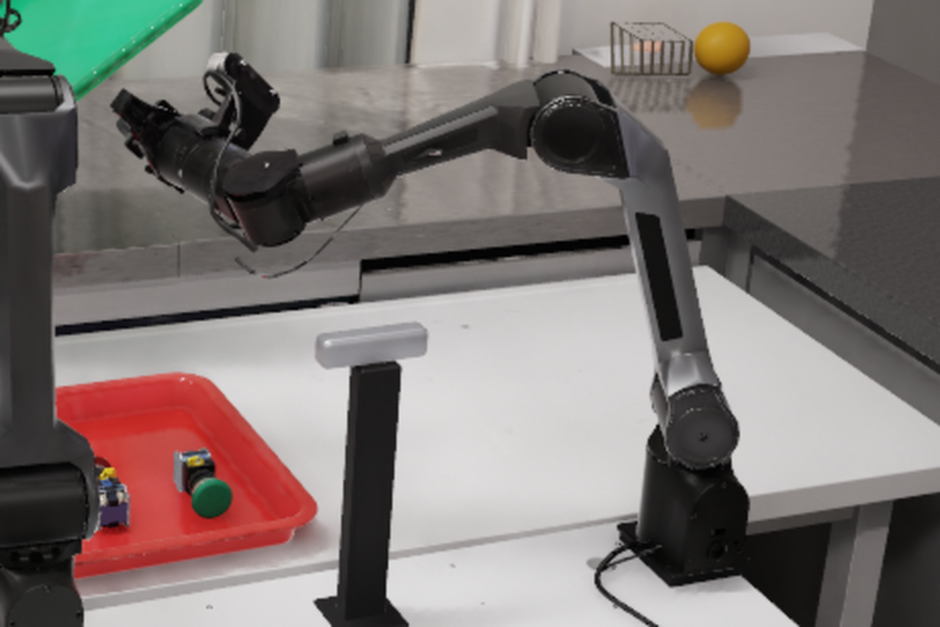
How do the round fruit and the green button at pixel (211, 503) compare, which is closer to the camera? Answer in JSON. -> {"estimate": "green button"}
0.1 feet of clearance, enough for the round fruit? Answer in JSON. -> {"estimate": false}
